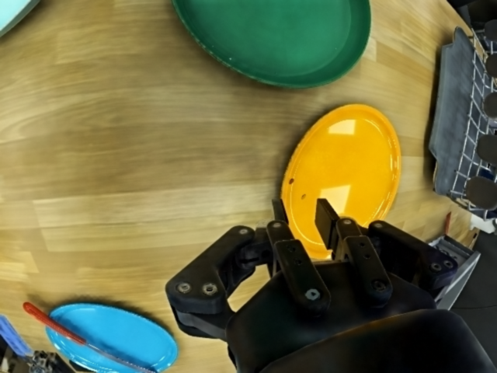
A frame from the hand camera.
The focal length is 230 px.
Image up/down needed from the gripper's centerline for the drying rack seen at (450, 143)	up
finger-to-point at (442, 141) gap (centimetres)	28.3
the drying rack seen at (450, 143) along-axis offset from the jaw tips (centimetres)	13.0
